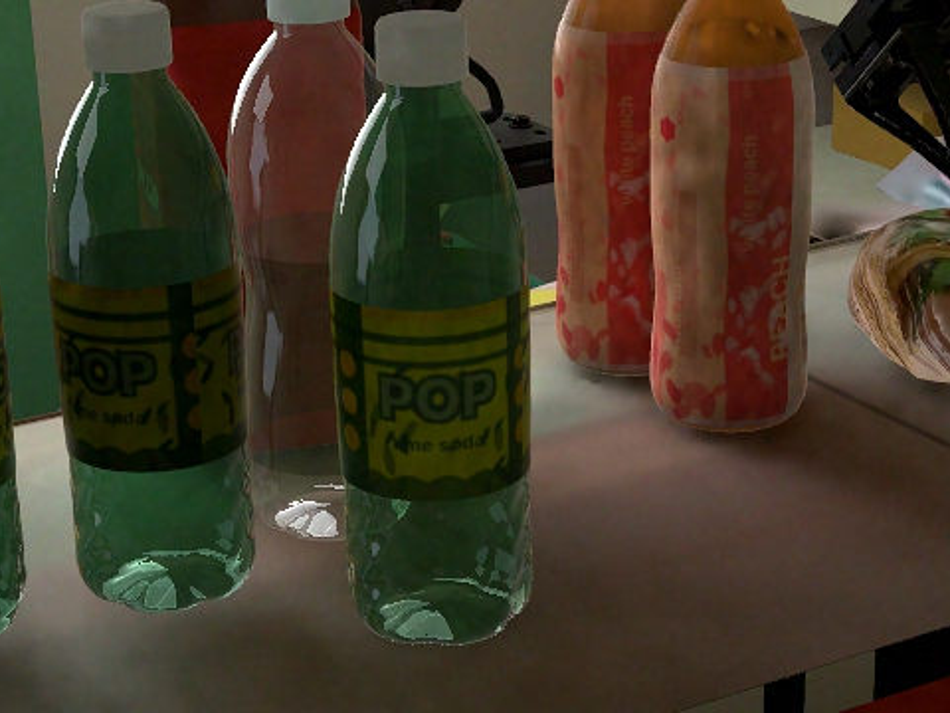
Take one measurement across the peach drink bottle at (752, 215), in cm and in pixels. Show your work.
Real size ≈ 6.4 cm
Opposite edges: (651, 215), (810, 215)
Size in the image = 810 - 651 = 159 px
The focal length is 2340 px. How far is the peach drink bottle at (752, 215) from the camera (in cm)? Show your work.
Depth = focal length · real size / size in the image = 2340 · 6.4 / 159 = 94.2 cm
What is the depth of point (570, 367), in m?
1.041
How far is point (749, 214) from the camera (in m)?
0.922
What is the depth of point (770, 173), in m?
0.918
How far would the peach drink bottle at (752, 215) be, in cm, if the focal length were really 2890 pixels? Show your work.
Depth = focal length · real size / size in the image = 2890 · 6.4 / 159 = 116.3 cm
